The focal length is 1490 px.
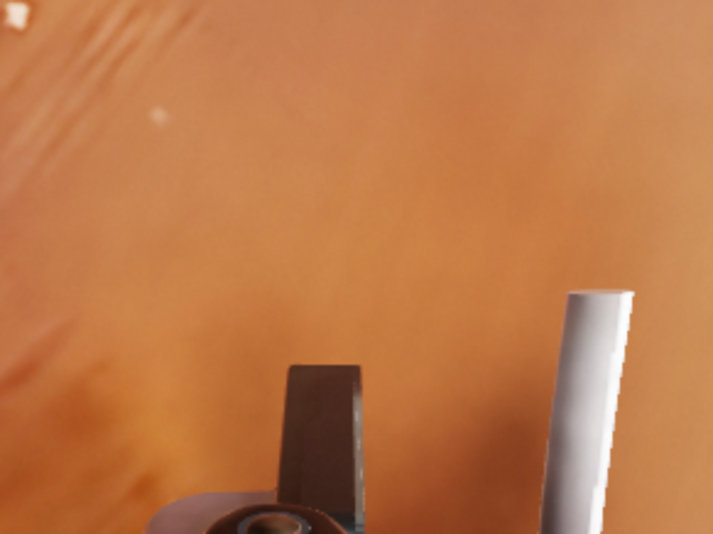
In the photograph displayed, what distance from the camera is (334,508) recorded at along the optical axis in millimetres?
131

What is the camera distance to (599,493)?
0.15 m

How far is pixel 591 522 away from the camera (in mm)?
154

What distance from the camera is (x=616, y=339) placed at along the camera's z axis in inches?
5.90

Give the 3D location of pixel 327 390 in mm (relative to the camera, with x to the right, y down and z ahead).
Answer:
(-3, 13, 156)

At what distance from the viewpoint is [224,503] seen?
13.6 centimetres

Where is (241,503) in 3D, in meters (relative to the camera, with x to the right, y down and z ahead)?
(-0.011, 0.022, 0.136)

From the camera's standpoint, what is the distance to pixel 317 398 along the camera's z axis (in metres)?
0.15

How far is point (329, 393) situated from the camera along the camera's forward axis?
0.16 meters

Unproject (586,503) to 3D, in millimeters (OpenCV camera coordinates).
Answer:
(24, 24, 153)

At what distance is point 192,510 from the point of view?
0.443 ft

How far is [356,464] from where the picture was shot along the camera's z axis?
0.457 feet
